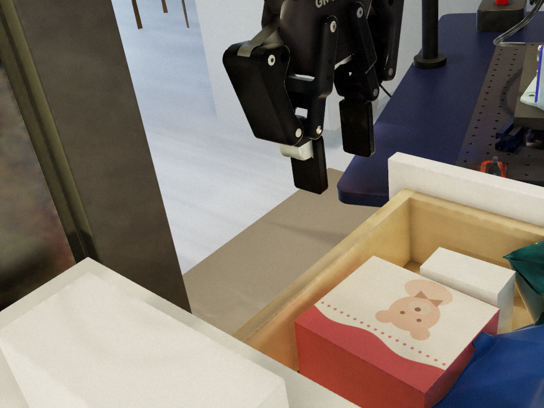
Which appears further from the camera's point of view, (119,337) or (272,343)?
(272,343)

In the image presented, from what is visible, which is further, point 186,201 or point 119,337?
point 186,201

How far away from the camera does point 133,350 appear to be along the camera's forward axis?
278 millimetres

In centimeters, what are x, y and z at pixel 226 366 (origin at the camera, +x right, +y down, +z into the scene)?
(-1.9, 6.7, 26.2)

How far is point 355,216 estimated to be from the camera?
211.7 centimetres

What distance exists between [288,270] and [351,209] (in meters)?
0.368

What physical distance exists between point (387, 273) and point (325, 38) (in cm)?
30.2

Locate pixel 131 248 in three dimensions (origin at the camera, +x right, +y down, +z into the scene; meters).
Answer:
(-0.110, 0.035, 0.501)

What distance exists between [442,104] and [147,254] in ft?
2.177

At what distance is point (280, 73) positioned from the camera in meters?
0.327

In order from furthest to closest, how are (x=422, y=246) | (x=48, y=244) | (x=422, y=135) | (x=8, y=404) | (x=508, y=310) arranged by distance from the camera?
(x=422, y=135)
(x=422, y=246)
(x=508, y=310)
(x=48, y=244)
(x=8, y=404)

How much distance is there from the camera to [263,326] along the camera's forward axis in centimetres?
53.1

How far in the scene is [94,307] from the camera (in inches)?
12.06

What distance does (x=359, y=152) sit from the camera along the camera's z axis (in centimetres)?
42.5

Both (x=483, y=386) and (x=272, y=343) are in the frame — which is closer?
(x=483, y=386)

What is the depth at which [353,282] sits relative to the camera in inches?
23.04

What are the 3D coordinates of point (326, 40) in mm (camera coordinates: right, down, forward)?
(30, -88, 344)

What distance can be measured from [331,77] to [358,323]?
254 mm

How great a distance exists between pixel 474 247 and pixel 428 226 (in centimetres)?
5.2

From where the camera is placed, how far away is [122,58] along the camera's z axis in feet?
1.460

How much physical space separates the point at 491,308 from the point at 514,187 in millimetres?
134

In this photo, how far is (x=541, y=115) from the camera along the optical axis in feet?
2.720

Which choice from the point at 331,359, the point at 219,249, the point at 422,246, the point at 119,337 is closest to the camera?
the point at 119,337
